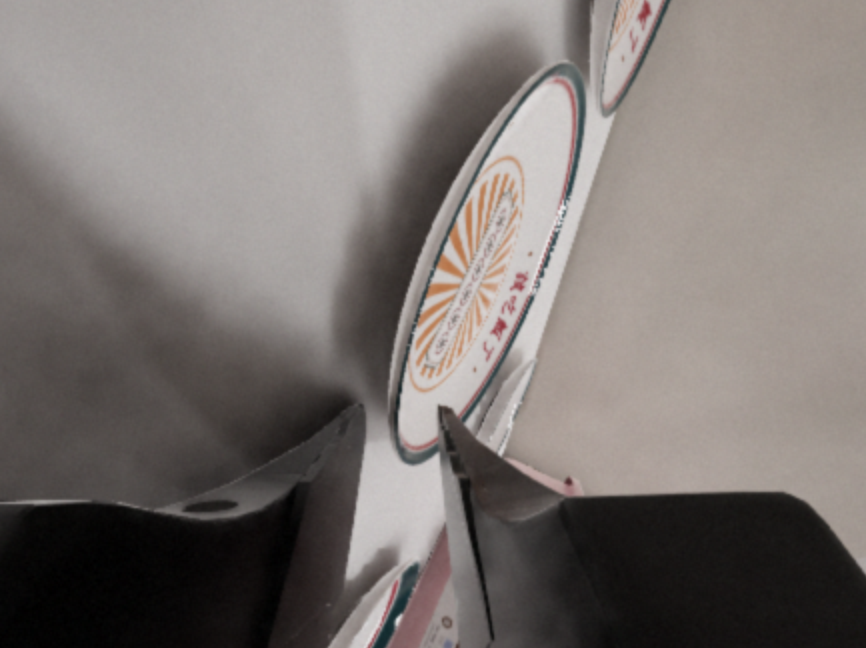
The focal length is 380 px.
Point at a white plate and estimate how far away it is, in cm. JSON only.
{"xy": [441, 311], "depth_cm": 15.6}
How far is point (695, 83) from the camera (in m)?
0.341
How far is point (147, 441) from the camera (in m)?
0.071
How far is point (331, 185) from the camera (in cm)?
8.6
